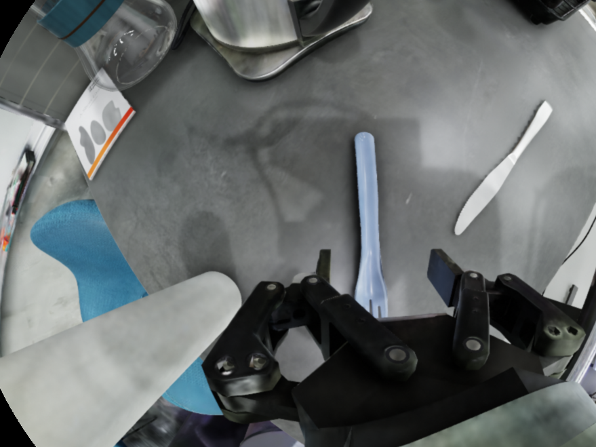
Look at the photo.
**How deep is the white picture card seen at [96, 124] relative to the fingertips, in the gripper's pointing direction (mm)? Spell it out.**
Eighty-eight millimetres

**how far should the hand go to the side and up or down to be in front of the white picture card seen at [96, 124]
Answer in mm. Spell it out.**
Left by three hundred thirty millimetres / up by one hundred twenty-eight millimetres

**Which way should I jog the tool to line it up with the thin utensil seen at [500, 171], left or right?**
Right

